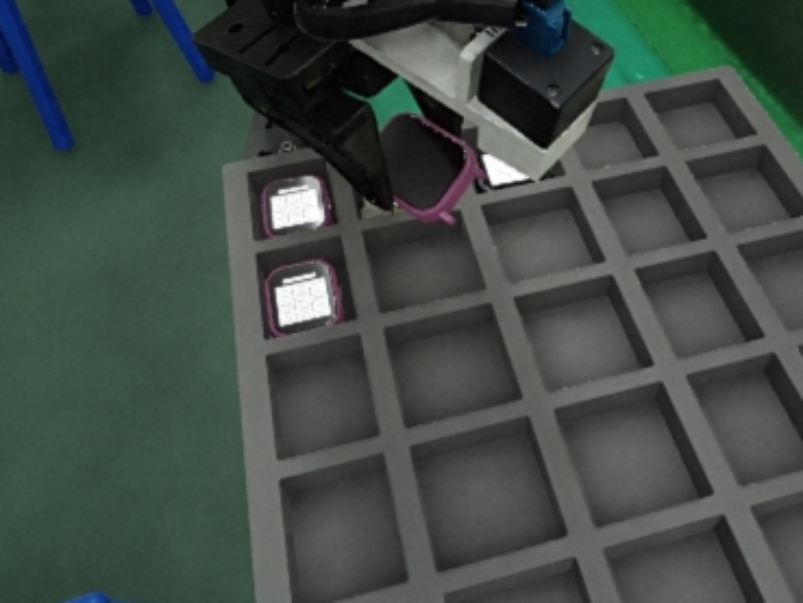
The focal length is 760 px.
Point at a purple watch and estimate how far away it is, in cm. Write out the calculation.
Position in the image: (423, 170)
Edge pixels: (400, 208), (446, 132)
Size in pixels = √((446 − 400)² + (208 − 132)²) = 89 px
Real size ≈ 4.0 cm
Distance = focal length × real size / size in pixels = 760 × 4.0 / 89 = 34.2 cm
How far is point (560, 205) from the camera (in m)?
0.479
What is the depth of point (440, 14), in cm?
21.7
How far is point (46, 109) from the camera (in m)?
1.595
